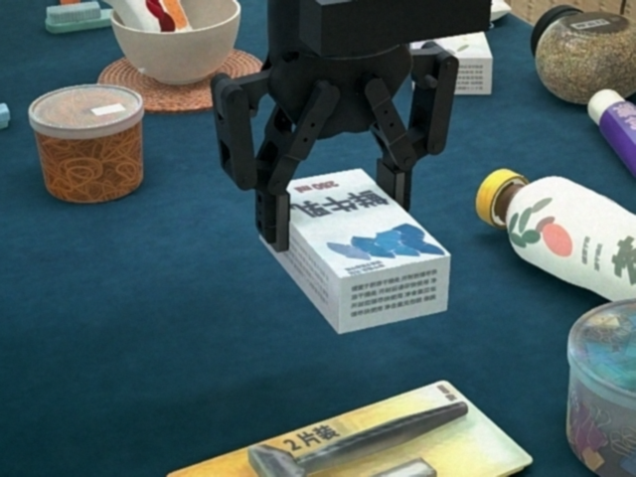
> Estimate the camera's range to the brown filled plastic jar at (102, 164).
Approx. 1038 millimetres.
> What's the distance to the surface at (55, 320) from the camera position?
Approx. 905 millimetres.
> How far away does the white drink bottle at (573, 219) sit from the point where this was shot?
Approx. 896 millimetres.
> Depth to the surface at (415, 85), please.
Approx. 762 millimetres.
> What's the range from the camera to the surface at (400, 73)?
Approx. 728 millimetres.
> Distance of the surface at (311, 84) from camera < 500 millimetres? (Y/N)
N.
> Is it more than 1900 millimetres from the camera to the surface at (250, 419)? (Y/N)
N.
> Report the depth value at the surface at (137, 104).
Approx. 1059 millimetres.
